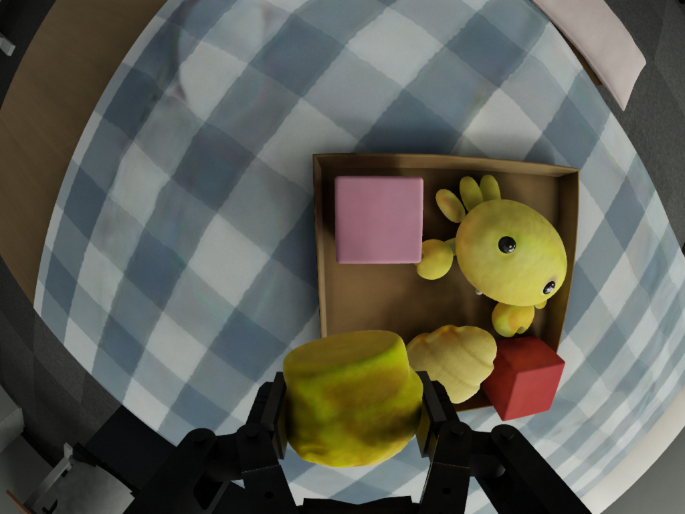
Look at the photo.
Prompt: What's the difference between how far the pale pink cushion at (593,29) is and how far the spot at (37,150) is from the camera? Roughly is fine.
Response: 32 centimeters

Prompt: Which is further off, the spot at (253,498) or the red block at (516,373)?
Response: the red block at (516,373)

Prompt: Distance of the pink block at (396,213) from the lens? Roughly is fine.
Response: 16 centimeters

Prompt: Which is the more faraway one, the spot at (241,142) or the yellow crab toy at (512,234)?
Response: the spot at (241,142)

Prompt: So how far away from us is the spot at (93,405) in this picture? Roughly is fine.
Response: 118 centimeters

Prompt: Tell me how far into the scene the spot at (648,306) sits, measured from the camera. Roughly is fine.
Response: 23 centimeters

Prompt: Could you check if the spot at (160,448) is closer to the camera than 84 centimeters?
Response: yes

